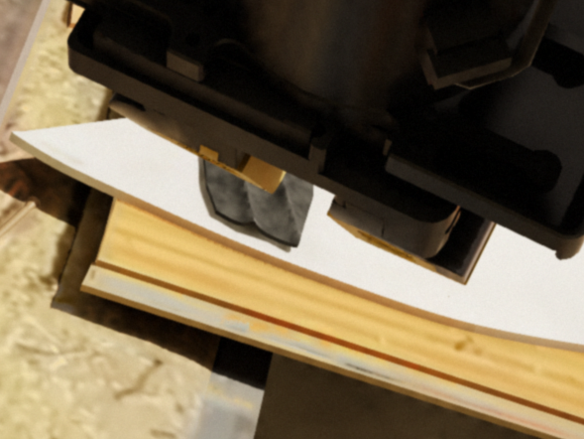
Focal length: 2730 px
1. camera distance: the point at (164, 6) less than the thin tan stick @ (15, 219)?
yes
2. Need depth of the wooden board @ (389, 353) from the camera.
66.1 centimetres
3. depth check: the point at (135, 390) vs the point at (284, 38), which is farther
the point at (135, 390)
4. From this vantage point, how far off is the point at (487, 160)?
44.1 centimetres
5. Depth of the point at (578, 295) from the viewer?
69.6 centimetres
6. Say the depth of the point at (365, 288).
67.1 centimetres
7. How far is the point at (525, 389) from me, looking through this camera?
66.7 centimetres
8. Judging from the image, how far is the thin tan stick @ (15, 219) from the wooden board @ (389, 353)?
9.8 centimetres
